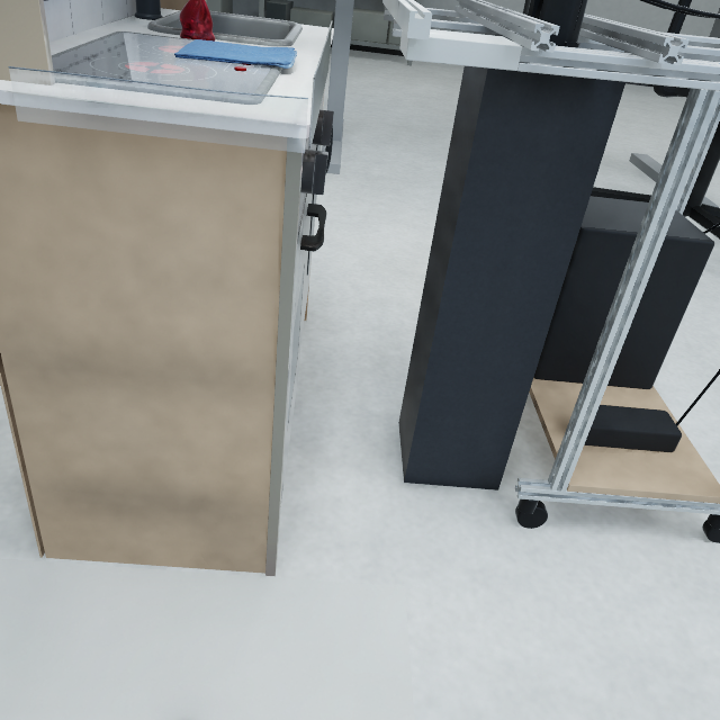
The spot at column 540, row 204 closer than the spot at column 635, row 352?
yes

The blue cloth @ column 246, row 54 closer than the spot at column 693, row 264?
yes

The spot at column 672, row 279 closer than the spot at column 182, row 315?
no

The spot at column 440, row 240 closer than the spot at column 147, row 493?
no

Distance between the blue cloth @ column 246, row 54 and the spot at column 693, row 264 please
approx 0.68 m

